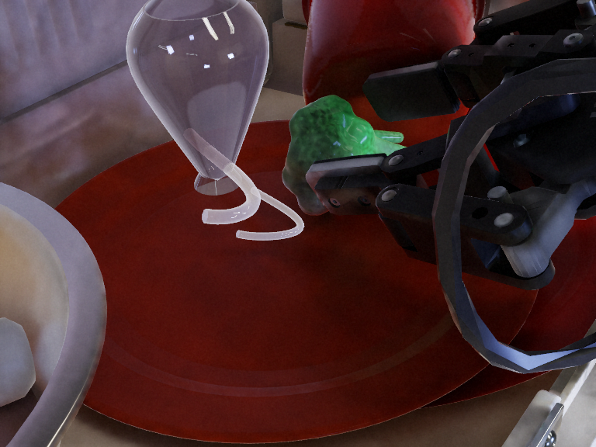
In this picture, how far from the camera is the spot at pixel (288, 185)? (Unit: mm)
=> ~341 mm.
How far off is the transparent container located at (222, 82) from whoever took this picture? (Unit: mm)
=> ~330 mm.
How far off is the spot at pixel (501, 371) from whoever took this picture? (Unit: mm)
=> ~271 mm.
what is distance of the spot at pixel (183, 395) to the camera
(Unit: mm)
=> ~267 mm.
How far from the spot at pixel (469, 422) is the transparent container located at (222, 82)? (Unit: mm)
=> ~167 mm.
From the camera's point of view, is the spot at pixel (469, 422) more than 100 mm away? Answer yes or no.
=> Yes.
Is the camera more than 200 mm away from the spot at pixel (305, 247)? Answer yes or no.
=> Yes.
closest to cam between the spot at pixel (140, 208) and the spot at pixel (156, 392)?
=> The spot at pixel (156, 392).
